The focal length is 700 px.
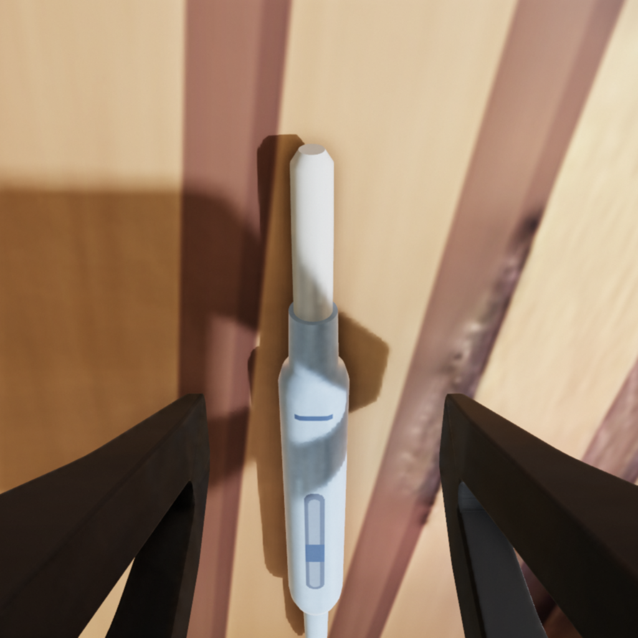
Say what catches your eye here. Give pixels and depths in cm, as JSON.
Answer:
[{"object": "light blue cleaning pen", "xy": [315, 377], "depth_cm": 11.4}]

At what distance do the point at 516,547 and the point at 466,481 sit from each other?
20 millimetres

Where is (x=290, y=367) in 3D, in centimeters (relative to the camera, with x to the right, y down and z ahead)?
(-0.5, 0.8, 11.6)

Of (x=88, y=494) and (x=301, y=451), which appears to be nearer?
(x=88, y=494)

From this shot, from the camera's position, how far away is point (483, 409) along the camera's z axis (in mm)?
98

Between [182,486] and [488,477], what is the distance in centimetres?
4.0

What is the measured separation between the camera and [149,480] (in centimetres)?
7.8

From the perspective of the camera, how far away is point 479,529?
9.8 centimetres

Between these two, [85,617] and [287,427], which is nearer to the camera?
[85,617]

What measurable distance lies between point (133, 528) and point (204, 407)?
0.123 feet

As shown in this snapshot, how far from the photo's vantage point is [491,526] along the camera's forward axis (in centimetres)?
9.9

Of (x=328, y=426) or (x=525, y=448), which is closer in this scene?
(x=525, y=448)

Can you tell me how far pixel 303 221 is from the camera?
0.10 metres

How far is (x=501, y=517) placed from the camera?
3.14 inches

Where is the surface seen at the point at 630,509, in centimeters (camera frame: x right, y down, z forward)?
(2.7, 1.7, 6.2)

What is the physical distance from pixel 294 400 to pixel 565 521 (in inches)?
2.36

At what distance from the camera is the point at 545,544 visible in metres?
0.07

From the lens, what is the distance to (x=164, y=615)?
9.1cm
